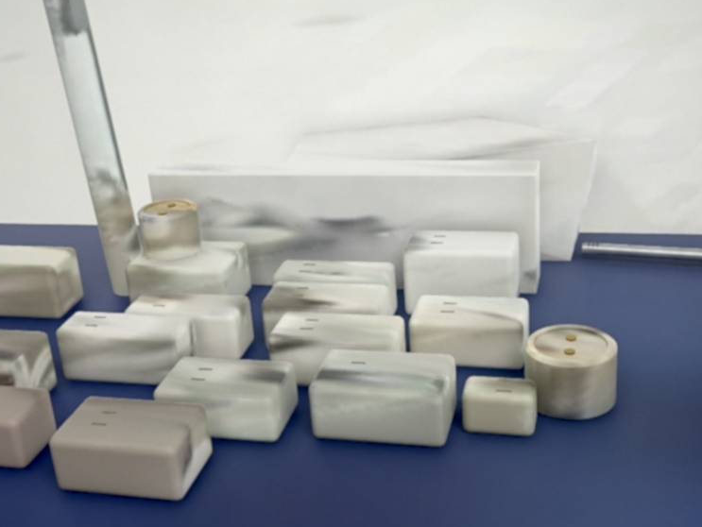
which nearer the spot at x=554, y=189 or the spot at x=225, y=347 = the spot at x=225, y=347
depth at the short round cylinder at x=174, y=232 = 0.61 m
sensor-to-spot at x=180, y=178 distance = 0.64 m
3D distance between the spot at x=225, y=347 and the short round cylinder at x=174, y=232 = 0.09 m
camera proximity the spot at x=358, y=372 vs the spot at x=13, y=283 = the spot at x=358, y=372
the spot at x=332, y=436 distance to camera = 0.48 m
